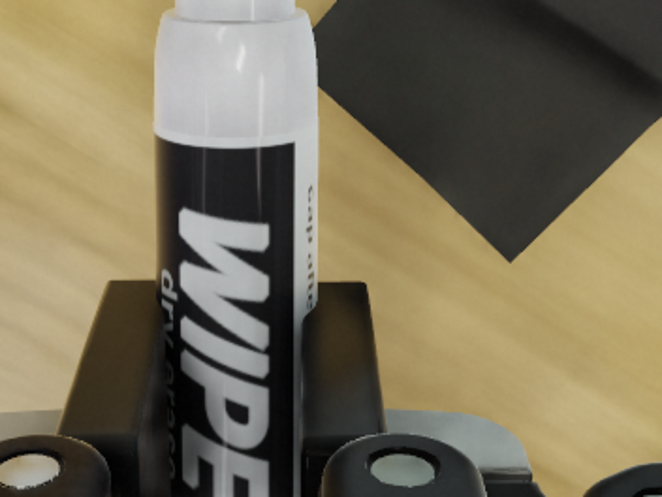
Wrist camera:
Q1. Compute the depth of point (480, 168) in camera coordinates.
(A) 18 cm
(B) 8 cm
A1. (A) 18 cm

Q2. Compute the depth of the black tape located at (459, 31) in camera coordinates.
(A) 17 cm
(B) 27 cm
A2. (A) 17 cm

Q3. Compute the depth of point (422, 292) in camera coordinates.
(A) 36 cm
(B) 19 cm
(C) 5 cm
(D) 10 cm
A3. (B) 19 cm

